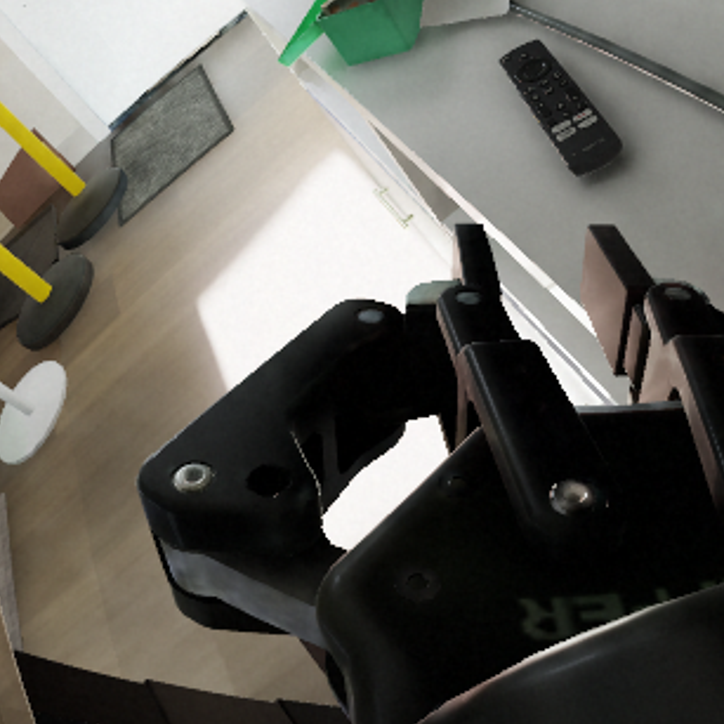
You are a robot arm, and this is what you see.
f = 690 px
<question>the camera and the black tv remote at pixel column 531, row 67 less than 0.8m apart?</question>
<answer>yes</answer>
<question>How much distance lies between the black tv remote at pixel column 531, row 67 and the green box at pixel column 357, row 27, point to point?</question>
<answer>roughly 0.203m</answer>
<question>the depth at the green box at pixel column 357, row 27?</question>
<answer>roughly 0.584m</answer>
